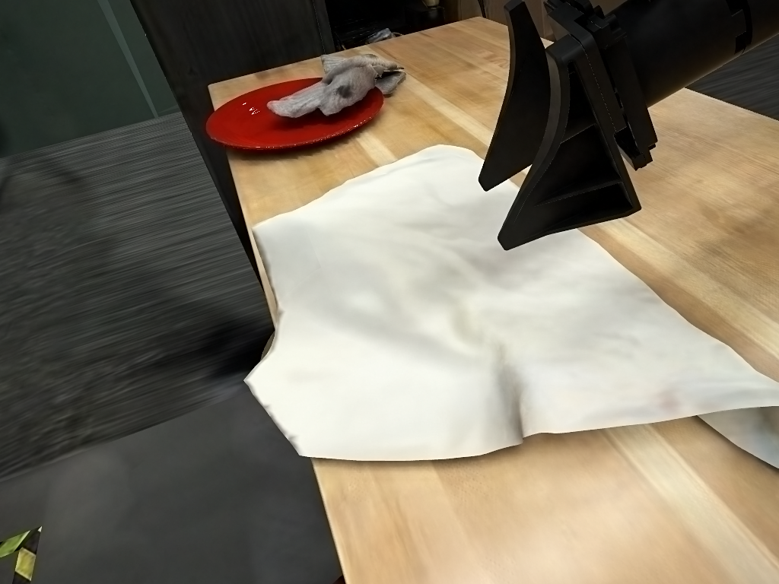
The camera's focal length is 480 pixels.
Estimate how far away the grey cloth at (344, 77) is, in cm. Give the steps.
True size ~ 19.7 cm
Edges: (267, 107), (390, 61)
Size in the image = sqrt((390 - 267)**2 + (107 - 61)**2) = 131 px
Distance from the camera = focal length * true size / size in the image = 480 * 19.7 / 131 = 72.2 cm
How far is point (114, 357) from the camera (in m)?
1.910
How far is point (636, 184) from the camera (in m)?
0.482
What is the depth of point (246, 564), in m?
1.239
